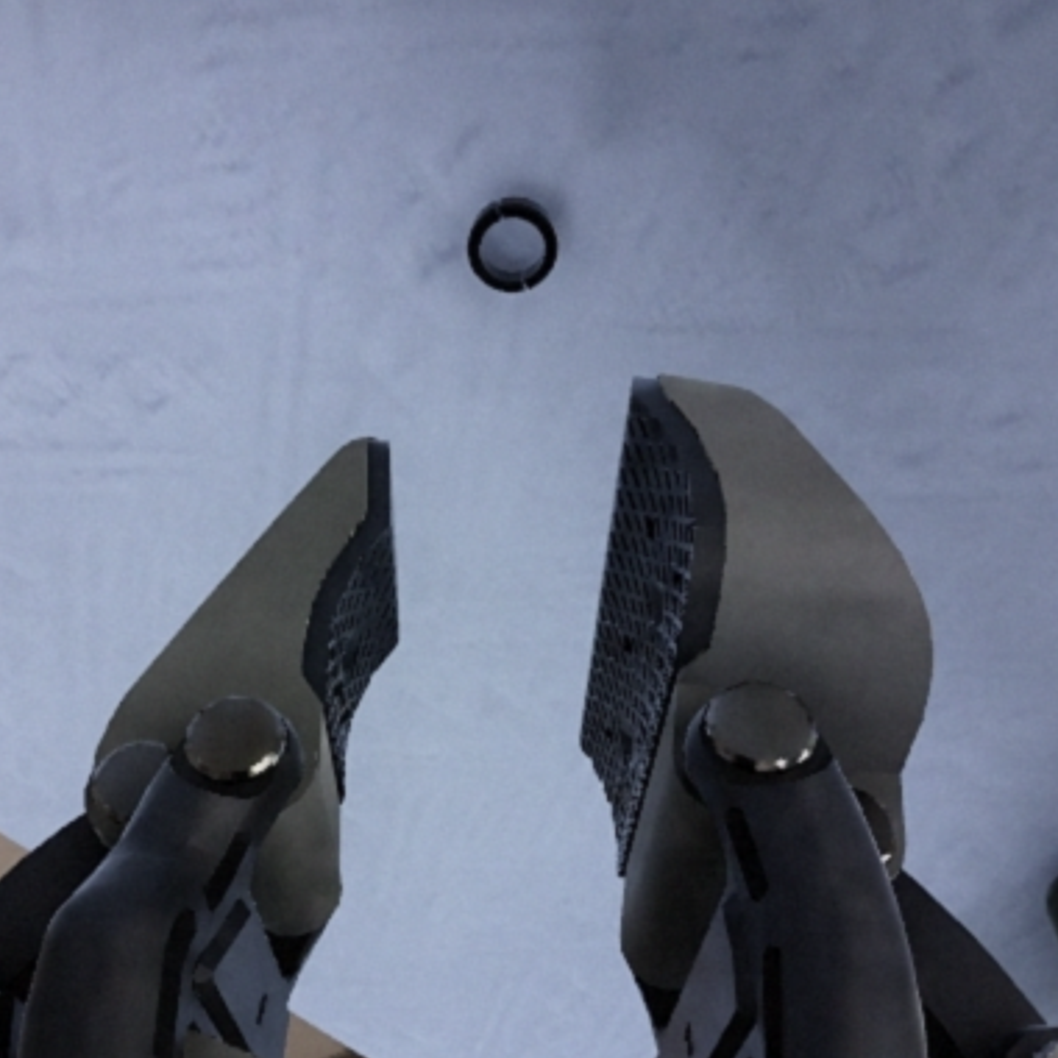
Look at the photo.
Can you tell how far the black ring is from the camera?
15 cm.
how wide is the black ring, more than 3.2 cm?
No.
